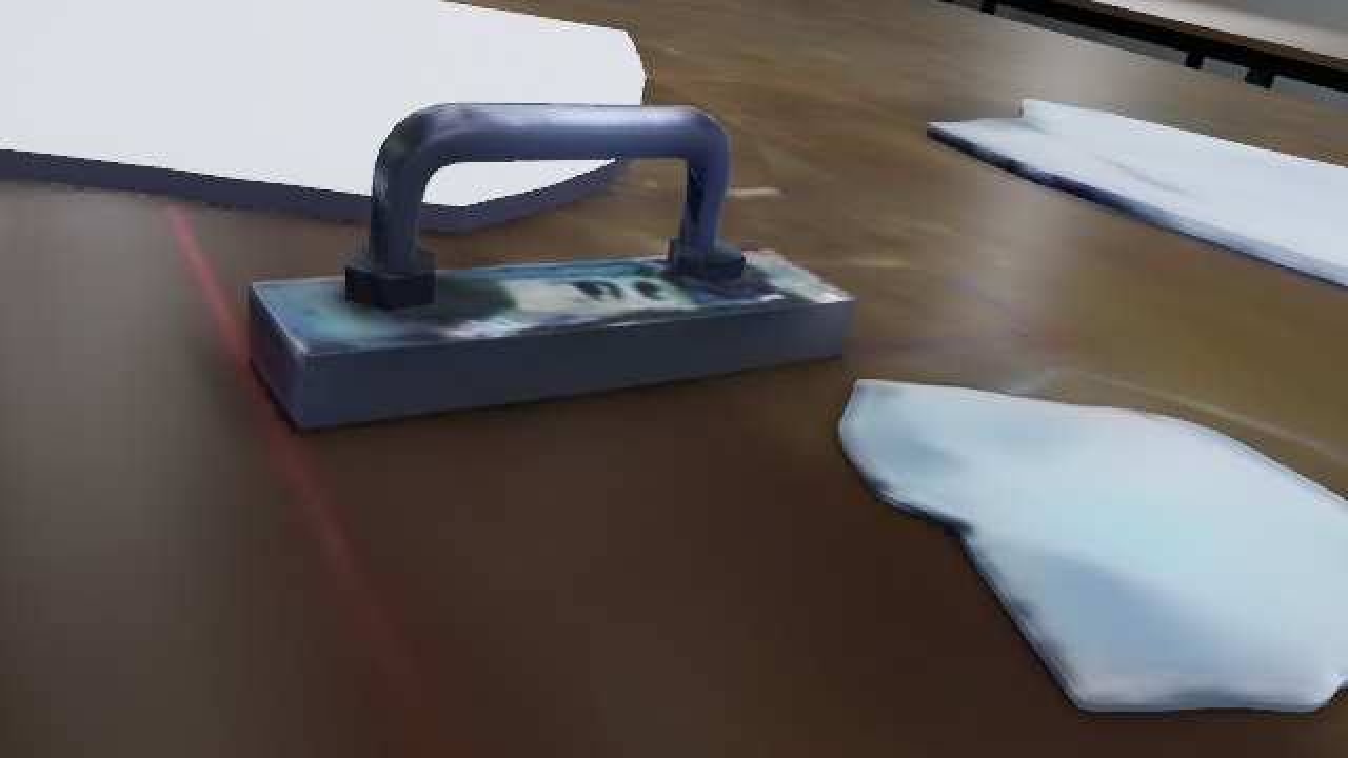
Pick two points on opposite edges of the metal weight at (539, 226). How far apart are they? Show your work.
Actual span ≈ 8.4 cm
Edge pixels: (524, 103), (561, 395)
Apparent span = √((561 - 524)² + (395 - 103)²) = 294 px
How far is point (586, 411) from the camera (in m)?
0.32
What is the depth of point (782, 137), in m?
0.71
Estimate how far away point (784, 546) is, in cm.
27.2
